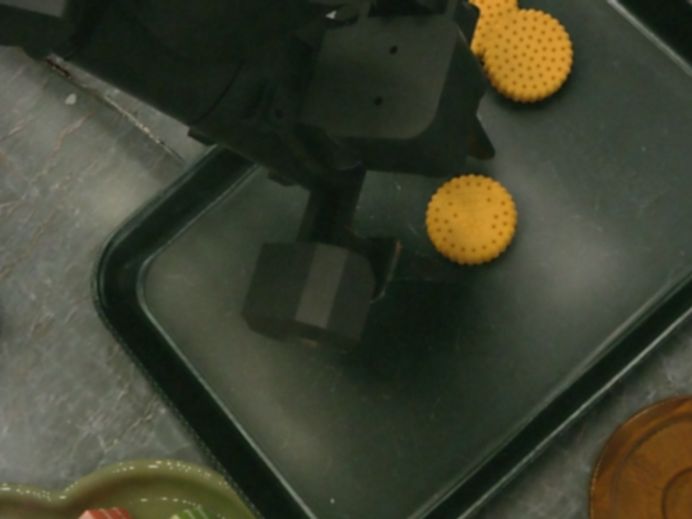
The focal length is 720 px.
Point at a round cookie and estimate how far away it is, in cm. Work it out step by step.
Location: (487, 217)
Edges: (471, 175), (471, 264)
Apparent span = 264 - 175 = 89 px
Actual span: about 4.9 cm
Distance from the camera = focal length * actual span / apparent span = 720 * 4.9 / 89 = 39.6 cm
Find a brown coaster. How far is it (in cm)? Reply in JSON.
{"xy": [681, 488], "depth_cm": 35.4}
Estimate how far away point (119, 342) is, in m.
0.38
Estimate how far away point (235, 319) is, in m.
0.40
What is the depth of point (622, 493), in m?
0.35
